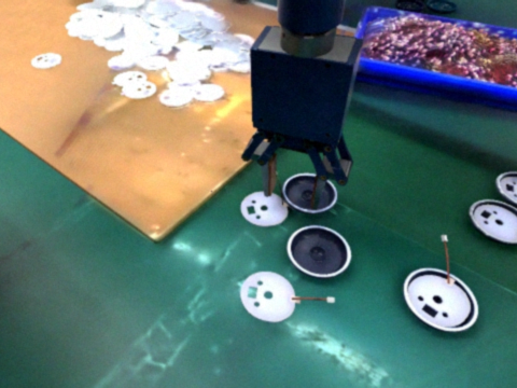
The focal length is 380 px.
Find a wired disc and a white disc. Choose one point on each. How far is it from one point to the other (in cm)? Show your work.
Wired disc: at (269, 218), depth: about 44.4 cm
White disc: at (177, 97), depth: about 61.0 cm
Gap in the image plane: about 22.6 cm
Depth gap = 61.0 - 44.4 = 16.6 cm
Distance = sqrt(gap in the image plane^2 + depth gap^2) = sqrt(22.6^2 + 16.6^2) = 28.0 cm
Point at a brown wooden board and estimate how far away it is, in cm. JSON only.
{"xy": [38, 110], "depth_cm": 59.6}
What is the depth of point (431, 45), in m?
0.66
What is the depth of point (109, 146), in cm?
53.3
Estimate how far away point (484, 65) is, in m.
0.63
